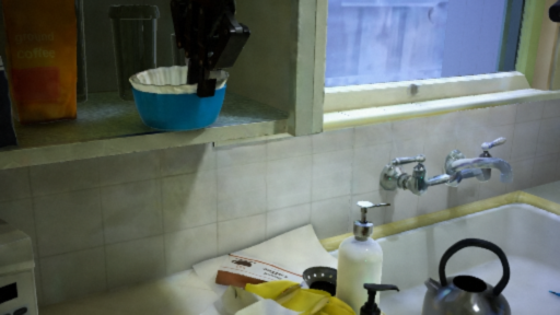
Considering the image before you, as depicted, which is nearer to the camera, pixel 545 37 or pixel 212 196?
pixel 212 196

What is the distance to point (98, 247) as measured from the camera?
102.7 centimetres

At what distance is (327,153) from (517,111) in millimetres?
614

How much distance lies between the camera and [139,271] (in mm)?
1081

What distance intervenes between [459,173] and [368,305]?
66.7 cm

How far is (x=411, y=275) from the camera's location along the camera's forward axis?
140.3 centimetres

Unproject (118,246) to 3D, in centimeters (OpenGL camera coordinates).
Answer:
(-29.1, -16.1, -104.6)

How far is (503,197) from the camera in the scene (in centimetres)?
157.7

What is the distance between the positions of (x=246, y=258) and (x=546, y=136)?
986 millimetres

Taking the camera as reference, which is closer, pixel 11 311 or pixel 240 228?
pixel 11 311

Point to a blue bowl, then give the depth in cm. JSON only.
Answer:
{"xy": [189, 105], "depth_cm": 70.0}

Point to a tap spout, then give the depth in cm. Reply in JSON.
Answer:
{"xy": [454, 165], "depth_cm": 129.3}

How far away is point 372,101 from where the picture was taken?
4.407 feet

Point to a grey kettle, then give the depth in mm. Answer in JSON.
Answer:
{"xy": [464, 295], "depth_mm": 1181}

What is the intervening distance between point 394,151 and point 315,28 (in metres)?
0.635

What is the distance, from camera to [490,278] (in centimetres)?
149.8

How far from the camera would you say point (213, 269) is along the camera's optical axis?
1128mm

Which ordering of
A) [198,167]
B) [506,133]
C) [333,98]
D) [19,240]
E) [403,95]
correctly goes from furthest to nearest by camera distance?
[506,133] > [403,95] > [333,98] > [198,167] > [19,240]

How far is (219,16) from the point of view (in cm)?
62.6

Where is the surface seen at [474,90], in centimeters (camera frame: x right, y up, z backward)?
(50.7, 17.6, -151.3)
